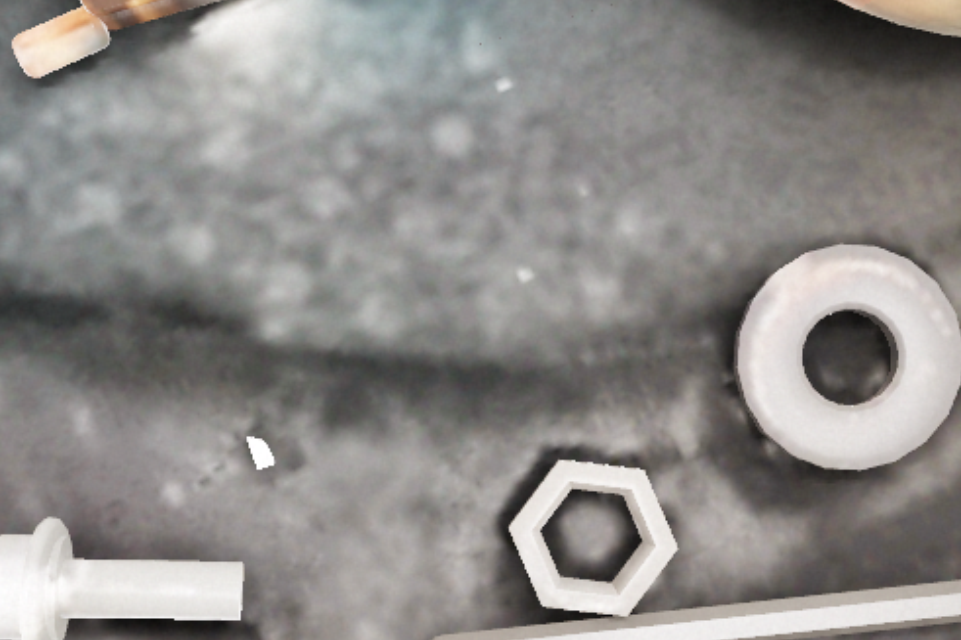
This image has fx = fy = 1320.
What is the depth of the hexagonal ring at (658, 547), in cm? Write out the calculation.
Actual size ≈ 1.4 cm
Edges: (509, 528), (677, 547)
Apparent size = √((677 - 509)² + (547 - 528)²) = 169 px
Distance = focal length × actual size / apparent size = 1320 × 1.4 / 169 = 10.9 cm
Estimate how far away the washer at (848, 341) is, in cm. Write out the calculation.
Actual size ≈ 1.9 cm
Edges: (848, 244), (848, 469)
Apparent size = 469 - 244 = 225 px
Distance = focal length × actual size / apparent size = 1320 × 1.9 / 225 = 11.1 cm
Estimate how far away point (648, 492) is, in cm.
11.3
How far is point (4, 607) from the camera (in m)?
0.108
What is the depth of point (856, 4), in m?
0.105
